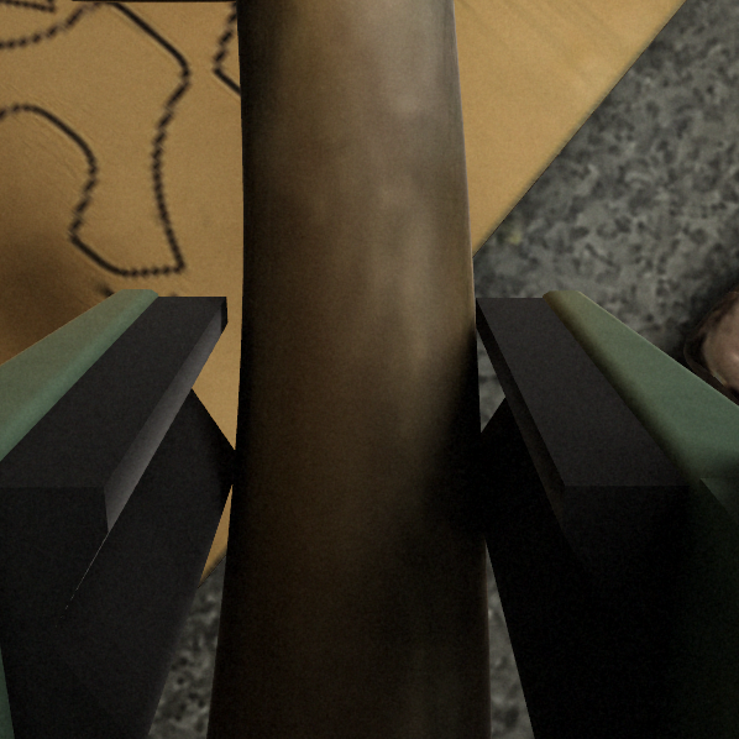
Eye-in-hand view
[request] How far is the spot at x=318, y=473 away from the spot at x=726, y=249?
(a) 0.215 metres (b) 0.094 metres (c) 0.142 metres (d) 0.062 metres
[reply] c
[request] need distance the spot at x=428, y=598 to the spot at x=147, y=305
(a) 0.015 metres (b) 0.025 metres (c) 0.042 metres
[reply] c
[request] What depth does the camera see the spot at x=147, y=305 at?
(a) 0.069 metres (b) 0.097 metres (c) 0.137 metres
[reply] b
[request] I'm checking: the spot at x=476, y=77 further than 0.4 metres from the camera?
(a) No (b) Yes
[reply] a
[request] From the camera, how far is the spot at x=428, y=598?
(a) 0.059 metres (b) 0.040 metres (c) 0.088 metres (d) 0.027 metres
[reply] c
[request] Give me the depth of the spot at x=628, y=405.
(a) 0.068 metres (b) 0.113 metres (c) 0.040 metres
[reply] a
